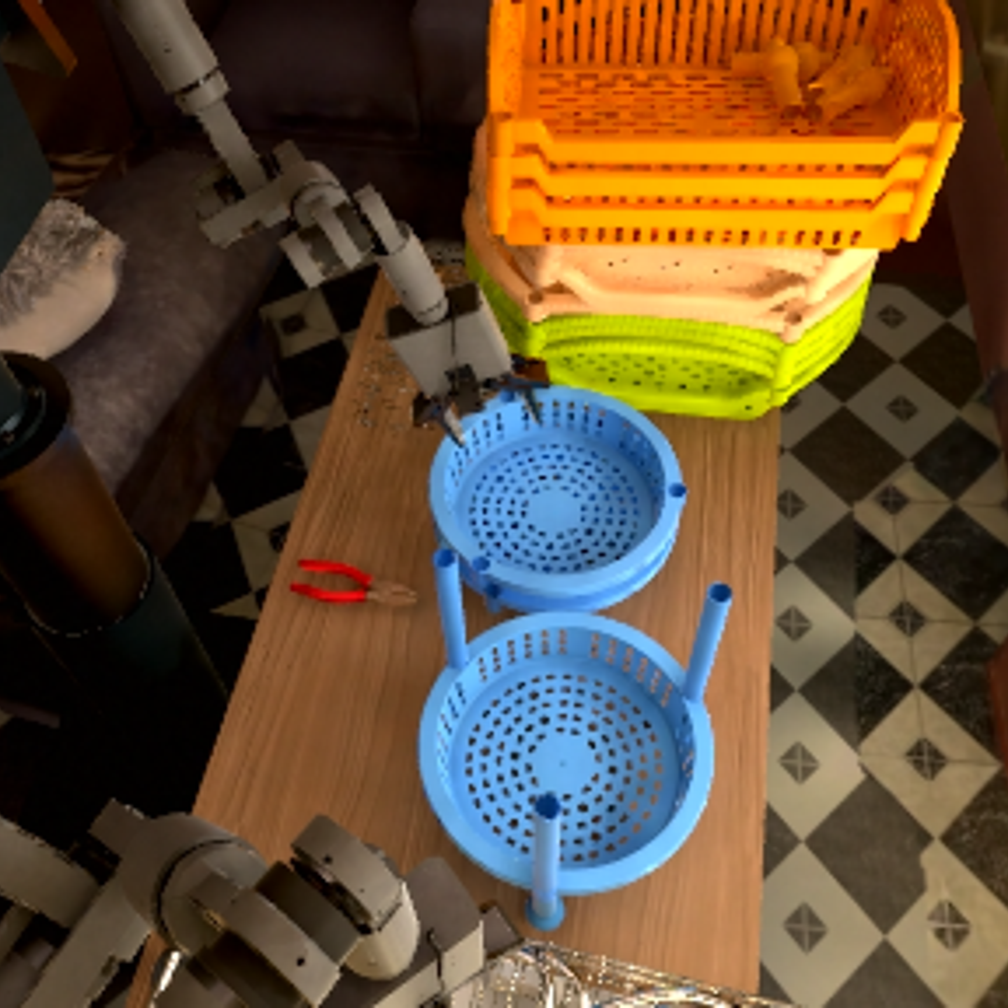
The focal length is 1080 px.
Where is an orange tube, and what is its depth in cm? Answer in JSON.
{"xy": [782, 61], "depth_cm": 117.6}
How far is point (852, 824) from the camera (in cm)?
182.9
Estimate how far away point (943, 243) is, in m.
2.635
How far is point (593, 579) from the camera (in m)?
1.168
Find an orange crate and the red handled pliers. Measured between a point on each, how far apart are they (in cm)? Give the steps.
Orange crate: pixel (729, 183), depth ≈ 106.0 cm
Red handled pliers: pixel (390, 589), depth ≈ 128.1 cm
Offset across the image ≈ 54.7 cm
Depth offset = 128.1 - 106.0 = 22.1 cm
Straight-line distance = sqrt(offset across the image^2 + depth offset^2) = sqrt(54.7^2 + 22.1^2) = 59.0 cm
